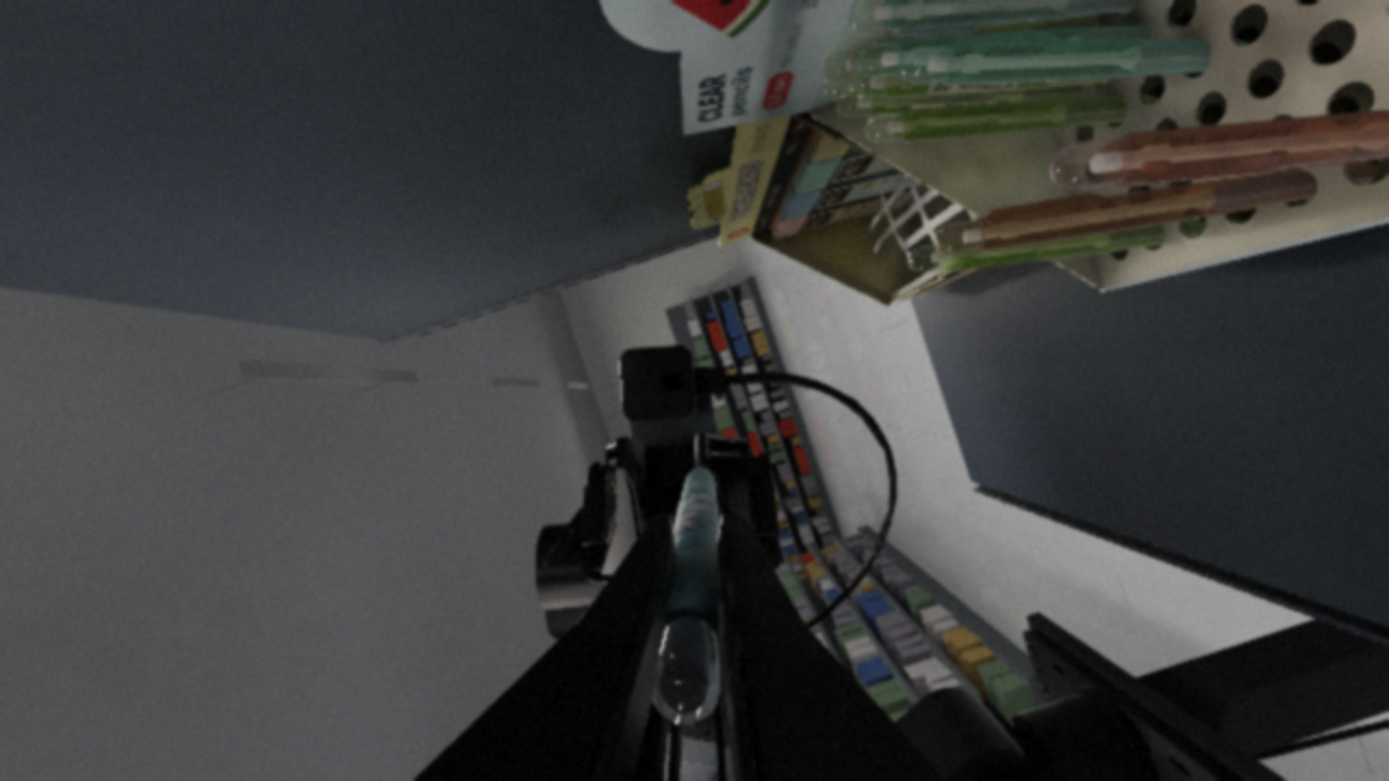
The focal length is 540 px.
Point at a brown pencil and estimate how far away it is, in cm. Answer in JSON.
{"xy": [997, 226], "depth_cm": 17.1}
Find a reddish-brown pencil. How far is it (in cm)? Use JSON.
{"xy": [1153, 161], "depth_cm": 11.6}
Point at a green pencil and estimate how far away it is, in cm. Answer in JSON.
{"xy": [875, 126], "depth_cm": 19.8}
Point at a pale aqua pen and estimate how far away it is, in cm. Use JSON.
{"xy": [686, 669], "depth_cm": 6.3}
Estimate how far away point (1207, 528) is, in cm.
28.4
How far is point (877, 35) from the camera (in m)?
0.210
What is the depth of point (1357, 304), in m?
0.192
